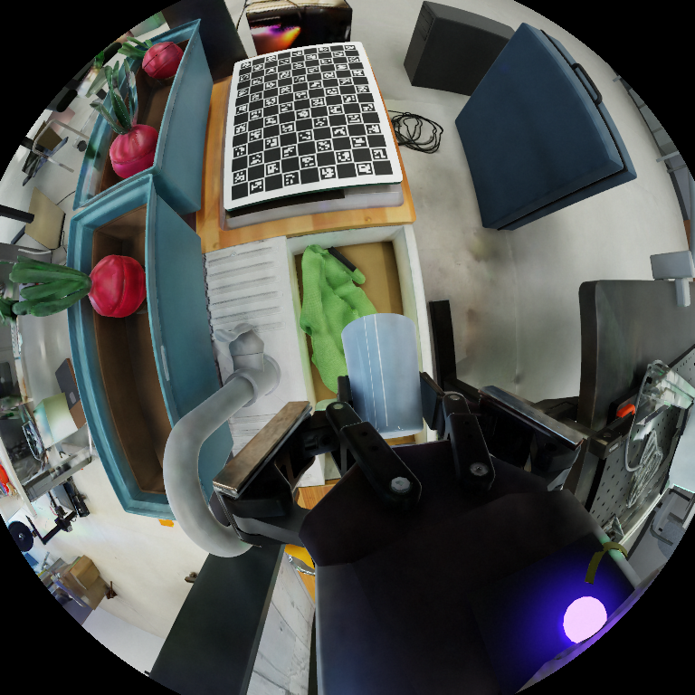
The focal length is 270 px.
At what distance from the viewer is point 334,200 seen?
278 millimetres

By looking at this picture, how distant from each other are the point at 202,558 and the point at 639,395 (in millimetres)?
1783

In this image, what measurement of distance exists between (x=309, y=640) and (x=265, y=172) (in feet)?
2.37

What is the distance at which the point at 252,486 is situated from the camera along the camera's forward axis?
70 millimetres

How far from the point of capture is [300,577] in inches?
13.66

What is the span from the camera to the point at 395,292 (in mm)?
381

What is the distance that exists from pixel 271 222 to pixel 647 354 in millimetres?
535

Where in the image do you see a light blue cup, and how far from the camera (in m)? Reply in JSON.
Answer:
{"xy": [381, 347], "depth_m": 0.144}

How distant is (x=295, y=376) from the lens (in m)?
0.31

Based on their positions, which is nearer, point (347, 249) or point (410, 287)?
point (410, 287)

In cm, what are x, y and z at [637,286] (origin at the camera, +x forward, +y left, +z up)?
(18.3, -36.5, 7.7)

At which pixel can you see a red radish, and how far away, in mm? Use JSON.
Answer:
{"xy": [105, 289], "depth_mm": 129}

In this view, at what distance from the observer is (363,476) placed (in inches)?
3.11

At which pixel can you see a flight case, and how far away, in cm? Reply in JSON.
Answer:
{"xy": [523, 146], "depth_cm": 49.2}

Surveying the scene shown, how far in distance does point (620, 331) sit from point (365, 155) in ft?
1.16

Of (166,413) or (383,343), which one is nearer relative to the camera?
(383,343)

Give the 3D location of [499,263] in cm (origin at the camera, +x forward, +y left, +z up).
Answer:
(87.5, -58.5, 32.3)

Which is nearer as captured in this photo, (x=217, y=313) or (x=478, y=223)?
(x=217, y=313)

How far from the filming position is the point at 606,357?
0.614 feet

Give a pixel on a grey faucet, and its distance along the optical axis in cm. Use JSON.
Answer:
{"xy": [185, 493], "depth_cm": 9.9}

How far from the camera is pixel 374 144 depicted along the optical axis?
23.8 cm
